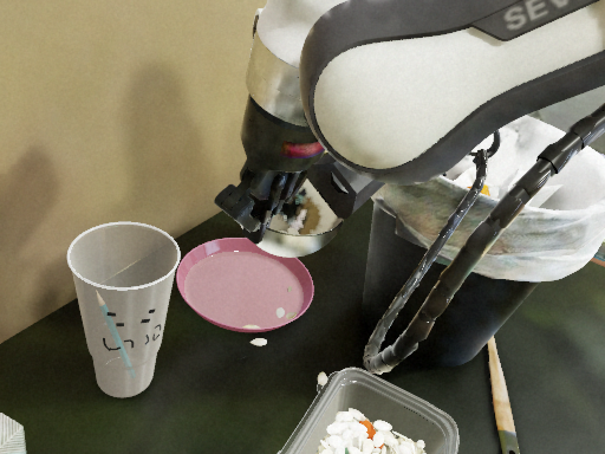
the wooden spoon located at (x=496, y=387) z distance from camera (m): 0.67
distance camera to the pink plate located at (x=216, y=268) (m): 0.76
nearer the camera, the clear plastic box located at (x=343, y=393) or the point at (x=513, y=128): clear plastic box located at (x=343, y=393)
